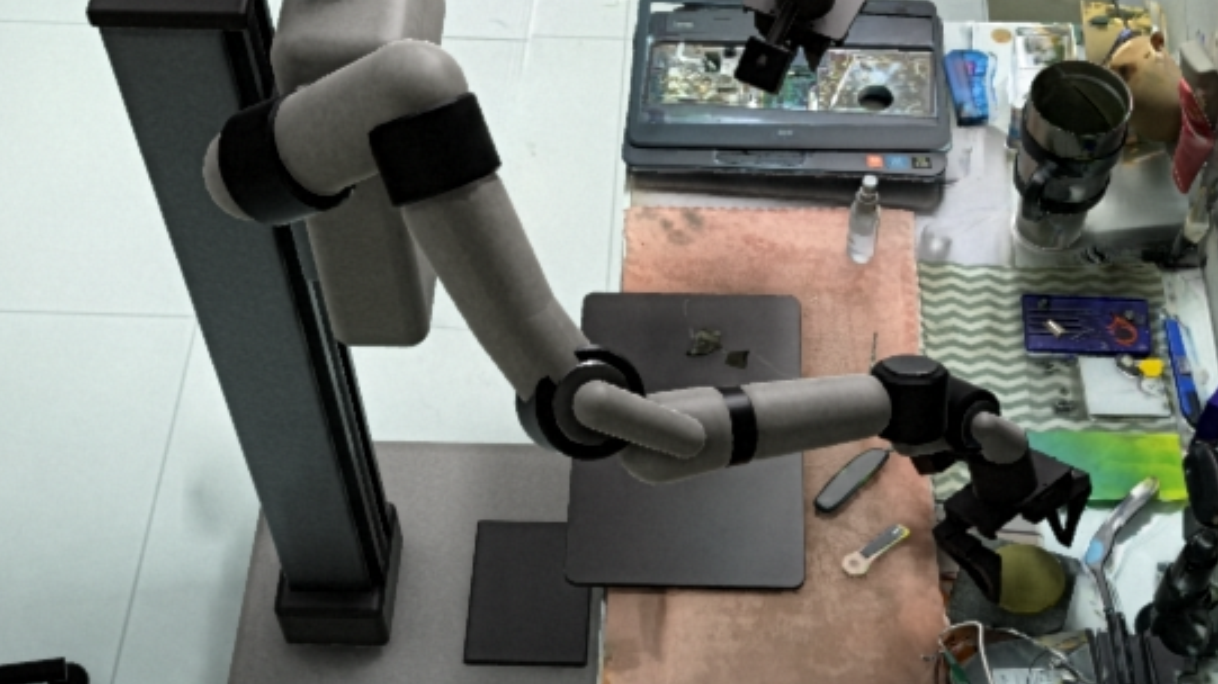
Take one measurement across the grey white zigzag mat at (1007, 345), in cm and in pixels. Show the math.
Physical size ≈ 24.6 cm
Edges: (920, 344), (1167, 349)
Size in pixels = √((1167 − 920)² + (349 − 344)²) = 247 px
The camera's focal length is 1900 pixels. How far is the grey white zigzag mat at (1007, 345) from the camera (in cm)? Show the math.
Depth = focal length × physical size / size in pixels = 1900 × 24.6 / 247 = 189.2 cm
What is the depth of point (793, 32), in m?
1.750
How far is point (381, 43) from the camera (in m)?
1.480
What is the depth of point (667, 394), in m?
1.479
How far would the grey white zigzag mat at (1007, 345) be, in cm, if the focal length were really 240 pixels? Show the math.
Depth = focal length × physical size / size in pixels = 240 × 24.6 / 247 = 23.9 cm
